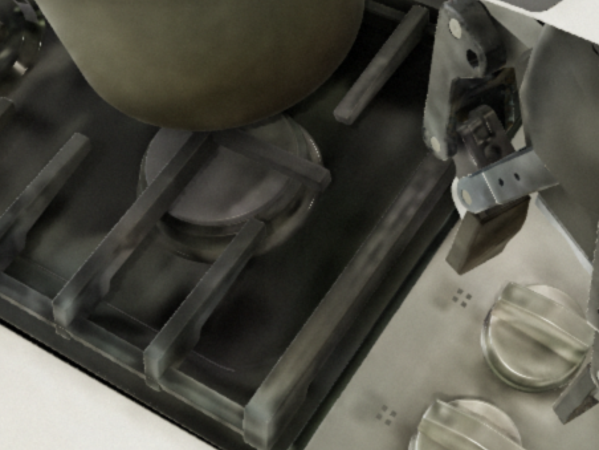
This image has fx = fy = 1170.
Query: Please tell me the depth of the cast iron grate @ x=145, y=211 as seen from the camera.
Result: 0.609 meters
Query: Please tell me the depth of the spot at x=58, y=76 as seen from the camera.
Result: 0.744 meters
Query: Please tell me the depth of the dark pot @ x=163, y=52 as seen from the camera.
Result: 0.554 meters
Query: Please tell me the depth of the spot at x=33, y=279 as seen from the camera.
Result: 0.641 meters
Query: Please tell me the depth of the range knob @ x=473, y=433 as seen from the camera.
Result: 0.508 meters
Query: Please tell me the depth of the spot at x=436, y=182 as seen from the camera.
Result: 0.590 meters
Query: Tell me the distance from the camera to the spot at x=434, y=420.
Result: 0.514 meters
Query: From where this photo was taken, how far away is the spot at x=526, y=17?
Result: 0.325 meters
